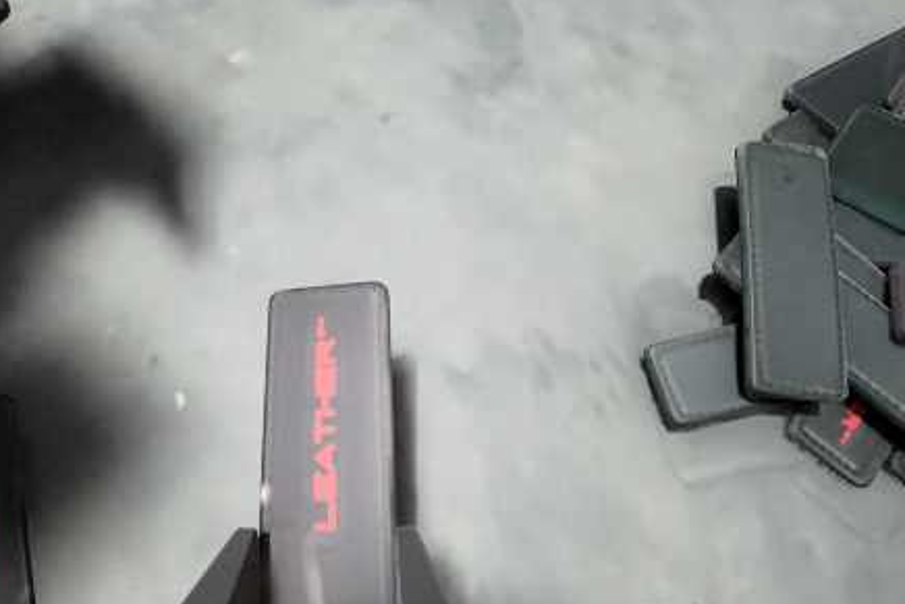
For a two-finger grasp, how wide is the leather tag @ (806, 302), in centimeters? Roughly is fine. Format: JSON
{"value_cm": 2}

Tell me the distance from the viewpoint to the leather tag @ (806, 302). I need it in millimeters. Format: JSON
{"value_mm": 144}

